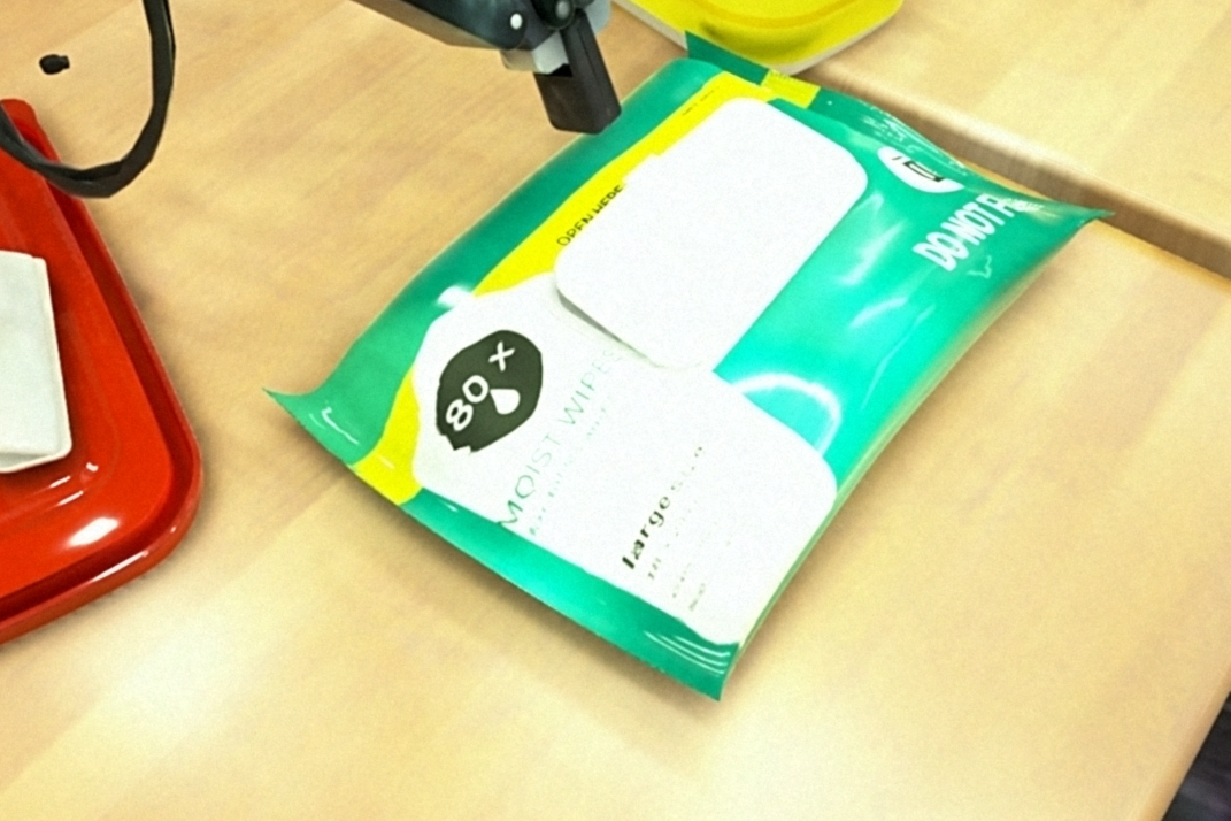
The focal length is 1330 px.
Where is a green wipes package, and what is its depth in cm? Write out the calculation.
Pixel: (515, 382)
Endpoints: (528, 175), (875, 457)
Apparent size = sqrt((875 - 528)**2 + (457 - 175)**2) = 447 px
Real size ~ 14.2 cm
Depth = focal length * real size / apparent size = 1330 * 14.2 / 447 = 42.3 cm
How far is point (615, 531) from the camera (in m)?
0.363
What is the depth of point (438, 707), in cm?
36.6
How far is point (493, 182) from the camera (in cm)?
50.9
